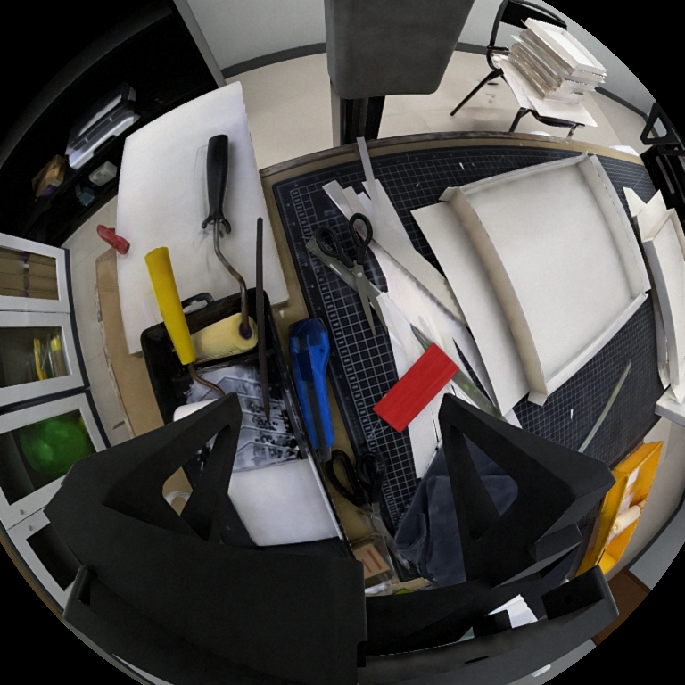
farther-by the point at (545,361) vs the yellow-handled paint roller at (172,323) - 7.1 cm
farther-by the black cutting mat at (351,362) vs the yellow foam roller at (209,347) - 5.6 cm
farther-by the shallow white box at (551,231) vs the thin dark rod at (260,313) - 5.4 cm
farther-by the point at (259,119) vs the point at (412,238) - 75.1 cm
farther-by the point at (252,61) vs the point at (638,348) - 64.4 cm
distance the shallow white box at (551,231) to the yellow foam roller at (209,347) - 44.7 cm
